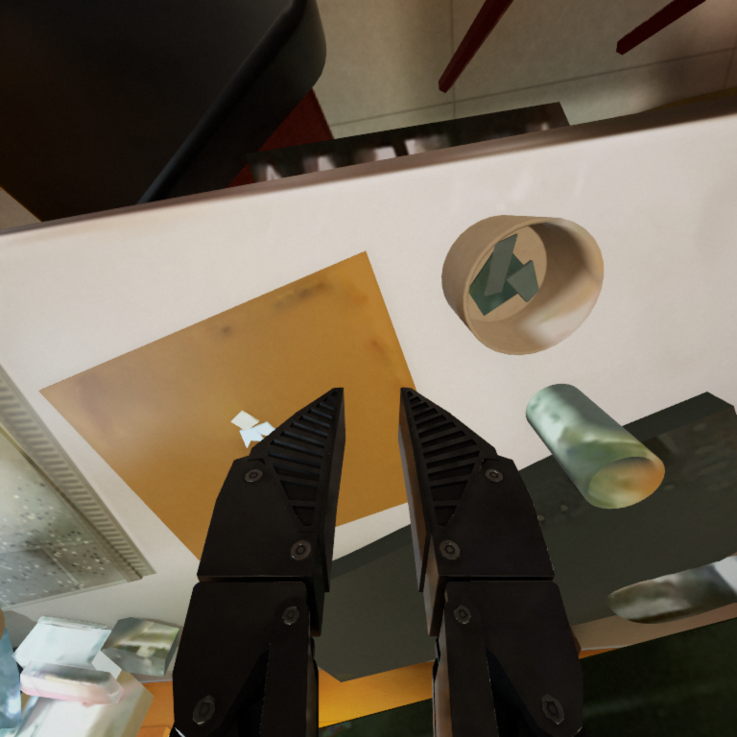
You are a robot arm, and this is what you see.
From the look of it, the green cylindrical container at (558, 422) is 18.3 cm from the camera.
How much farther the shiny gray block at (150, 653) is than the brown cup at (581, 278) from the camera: 17.3 cm.
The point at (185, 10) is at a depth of 42.6 cm.
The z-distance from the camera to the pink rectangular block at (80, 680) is 31.5 cm.
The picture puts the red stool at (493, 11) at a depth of 43.8 cm.
